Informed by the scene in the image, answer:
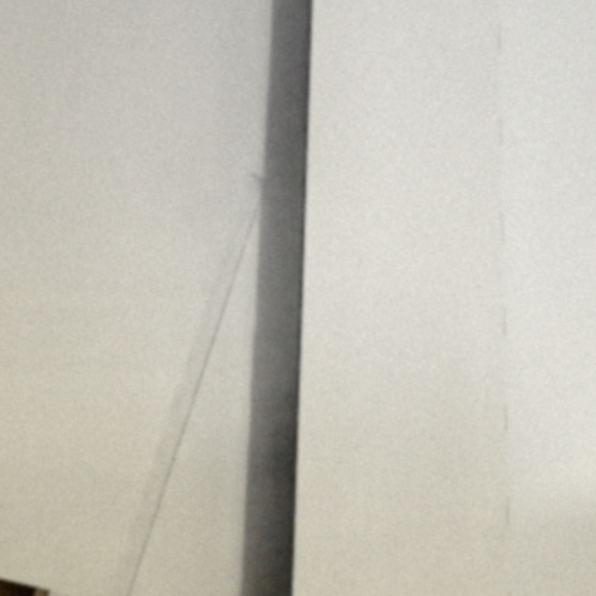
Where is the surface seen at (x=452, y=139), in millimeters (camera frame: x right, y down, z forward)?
(47, -46, 219)

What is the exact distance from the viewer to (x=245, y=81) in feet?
0.62

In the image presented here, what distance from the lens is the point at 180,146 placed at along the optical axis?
0.575ft

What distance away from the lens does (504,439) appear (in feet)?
0.69

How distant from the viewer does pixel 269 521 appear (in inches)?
6.62

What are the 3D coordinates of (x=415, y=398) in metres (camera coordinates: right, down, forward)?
(0.031, 0.026, 0.186)

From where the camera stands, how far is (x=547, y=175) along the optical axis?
0.25 metres

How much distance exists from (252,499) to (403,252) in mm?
75

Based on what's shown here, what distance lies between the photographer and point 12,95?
0.15 metres

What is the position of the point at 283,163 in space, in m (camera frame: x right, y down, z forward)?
(-0.003, -0.034, 0.192)

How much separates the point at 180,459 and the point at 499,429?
100 mm

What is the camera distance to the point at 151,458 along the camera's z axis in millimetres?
155

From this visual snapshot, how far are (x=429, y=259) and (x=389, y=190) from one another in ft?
0.07

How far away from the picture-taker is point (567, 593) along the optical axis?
213 mm

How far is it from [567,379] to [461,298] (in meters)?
0.06

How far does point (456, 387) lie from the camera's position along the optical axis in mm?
199

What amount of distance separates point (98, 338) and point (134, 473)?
0.097ft
